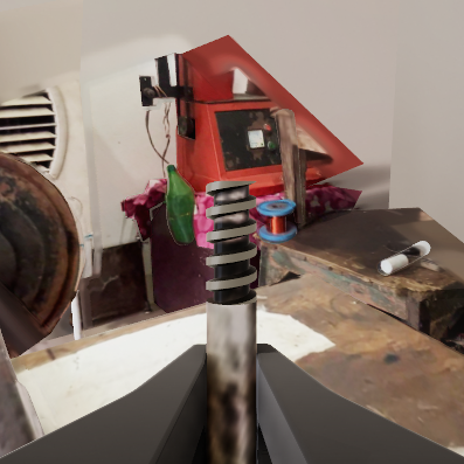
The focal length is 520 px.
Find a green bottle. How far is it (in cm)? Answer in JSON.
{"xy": [184, 230], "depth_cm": 198.5}
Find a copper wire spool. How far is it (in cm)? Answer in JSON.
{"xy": [277, 215], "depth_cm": 186.3}
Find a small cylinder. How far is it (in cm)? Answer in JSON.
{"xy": [399, 258], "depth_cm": 162.6}
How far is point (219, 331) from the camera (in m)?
0.083
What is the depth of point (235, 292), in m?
0.084
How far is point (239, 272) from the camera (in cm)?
8.5
